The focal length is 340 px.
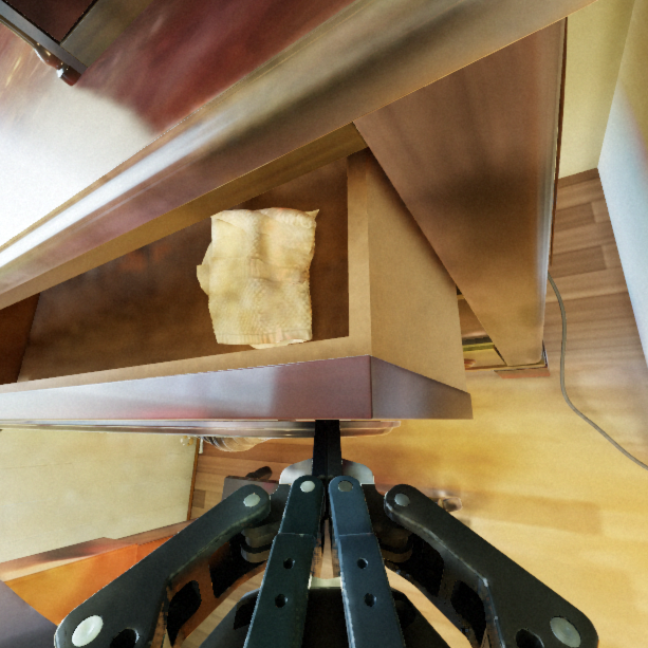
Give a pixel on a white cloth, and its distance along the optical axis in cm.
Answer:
(263,250), 33.4 cm

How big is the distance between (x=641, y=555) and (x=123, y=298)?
1011mm

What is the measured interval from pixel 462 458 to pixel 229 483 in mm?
640

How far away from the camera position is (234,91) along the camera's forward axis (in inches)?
3.89

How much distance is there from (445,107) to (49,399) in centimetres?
25.5

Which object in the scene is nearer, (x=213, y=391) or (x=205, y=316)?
(x=213, y=391)

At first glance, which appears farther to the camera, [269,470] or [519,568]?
[269,470]

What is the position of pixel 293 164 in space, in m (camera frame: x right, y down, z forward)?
(-0.012, -0.062, 0.131)

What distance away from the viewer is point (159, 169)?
120 millimetres

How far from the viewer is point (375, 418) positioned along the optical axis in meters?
0.100

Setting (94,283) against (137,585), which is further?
(94,283)

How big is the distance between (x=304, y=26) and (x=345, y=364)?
91mm

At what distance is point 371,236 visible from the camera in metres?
0.123

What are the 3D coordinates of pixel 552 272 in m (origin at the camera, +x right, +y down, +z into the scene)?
(0.538, -0.122, 0.793)

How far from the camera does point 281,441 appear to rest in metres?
1.083

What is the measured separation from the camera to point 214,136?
105 millimetres

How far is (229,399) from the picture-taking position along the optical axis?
0.420 feet

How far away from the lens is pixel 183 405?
0.464ft
